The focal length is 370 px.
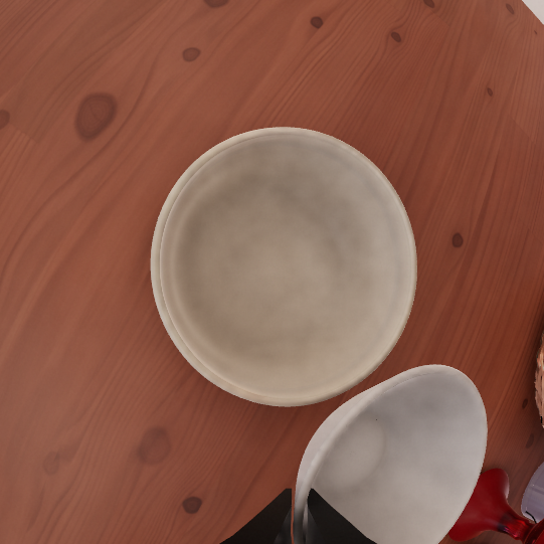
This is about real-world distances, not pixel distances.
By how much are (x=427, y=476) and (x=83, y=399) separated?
17.6 centimetres

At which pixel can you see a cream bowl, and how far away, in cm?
[258,270], 20.1 cm

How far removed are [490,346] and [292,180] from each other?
8.14 inches

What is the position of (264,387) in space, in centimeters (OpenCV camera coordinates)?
(-0.3, 5.0, 15.4)

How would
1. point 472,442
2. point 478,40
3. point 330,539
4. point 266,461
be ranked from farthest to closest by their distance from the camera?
point 478,40, point 266,461, point 472,442, point 330,539

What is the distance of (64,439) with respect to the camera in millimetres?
173

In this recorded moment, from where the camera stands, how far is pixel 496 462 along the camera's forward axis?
0.851 feet

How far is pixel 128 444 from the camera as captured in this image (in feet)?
0.602

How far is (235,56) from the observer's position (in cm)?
20.4

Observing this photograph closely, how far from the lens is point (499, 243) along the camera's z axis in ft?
0.851

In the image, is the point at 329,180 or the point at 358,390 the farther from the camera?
the point at 358,390

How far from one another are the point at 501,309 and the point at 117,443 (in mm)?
291

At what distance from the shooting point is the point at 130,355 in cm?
18.6

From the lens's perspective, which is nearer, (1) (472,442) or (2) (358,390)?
(1) (472,442)

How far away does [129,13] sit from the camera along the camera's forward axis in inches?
7.27

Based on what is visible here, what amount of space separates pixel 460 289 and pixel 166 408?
0.213 meters

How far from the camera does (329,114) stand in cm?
22.0

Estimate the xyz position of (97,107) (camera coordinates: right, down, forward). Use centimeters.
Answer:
(-10.2, -9.2, 18.1)
